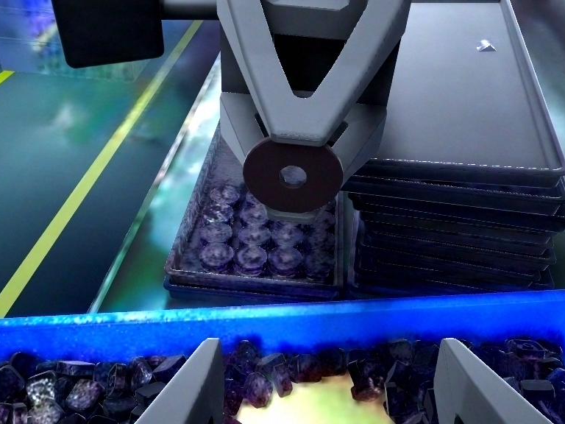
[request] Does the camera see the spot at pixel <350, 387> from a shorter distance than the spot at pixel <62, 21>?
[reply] Nope.
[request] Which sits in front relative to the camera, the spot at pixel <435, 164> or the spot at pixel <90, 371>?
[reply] spot at pixel <435, 164>
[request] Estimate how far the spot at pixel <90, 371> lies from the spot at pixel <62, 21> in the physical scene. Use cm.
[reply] 24.7
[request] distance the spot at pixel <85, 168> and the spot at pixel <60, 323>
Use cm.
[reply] 161.2
